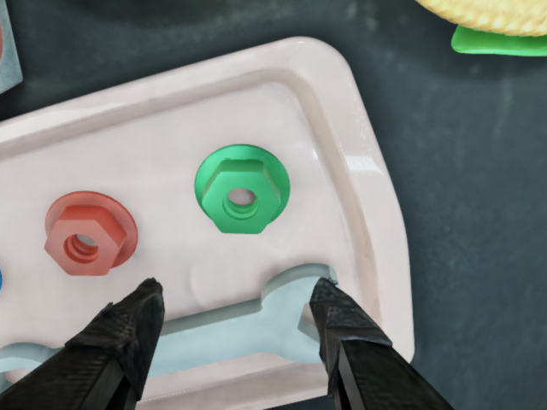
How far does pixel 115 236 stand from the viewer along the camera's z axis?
17.6cm

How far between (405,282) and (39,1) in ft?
0.513

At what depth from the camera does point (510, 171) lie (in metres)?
0.179

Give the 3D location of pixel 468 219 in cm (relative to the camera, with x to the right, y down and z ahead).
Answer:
(7.4, 0.6, 18.9)

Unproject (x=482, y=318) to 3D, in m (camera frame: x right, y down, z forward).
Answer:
(0.089, 0.048, 0.212)

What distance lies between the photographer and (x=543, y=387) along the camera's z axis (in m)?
0.232

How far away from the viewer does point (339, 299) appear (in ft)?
0.409

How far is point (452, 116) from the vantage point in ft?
0.556

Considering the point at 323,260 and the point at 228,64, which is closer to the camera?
the point at 228,64

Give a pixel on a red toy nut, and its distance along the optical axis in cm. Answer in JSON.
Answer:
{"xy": [112, 217], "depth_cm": 18.0}

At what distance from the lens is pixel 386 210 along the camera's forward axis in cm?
17.2

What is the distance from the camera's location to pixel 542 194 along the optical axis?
184 millimetres

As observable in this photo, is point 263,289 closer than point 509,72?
No

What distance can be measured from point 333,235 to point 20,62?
12.3 cm

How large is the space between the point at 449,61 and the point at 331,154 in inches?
1.89

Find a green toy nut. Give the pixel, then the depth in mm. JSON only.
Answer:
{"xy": [215, 202], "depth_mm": 166}

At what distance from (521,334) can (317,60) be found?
0.154 meters

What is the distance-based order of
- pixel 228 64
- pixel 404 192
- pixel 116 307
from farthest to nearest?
1. pixel 404 192
2. pixel 228 64
3. pixel 116 307

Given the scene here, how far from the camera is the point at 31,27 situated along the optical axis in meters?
0.155
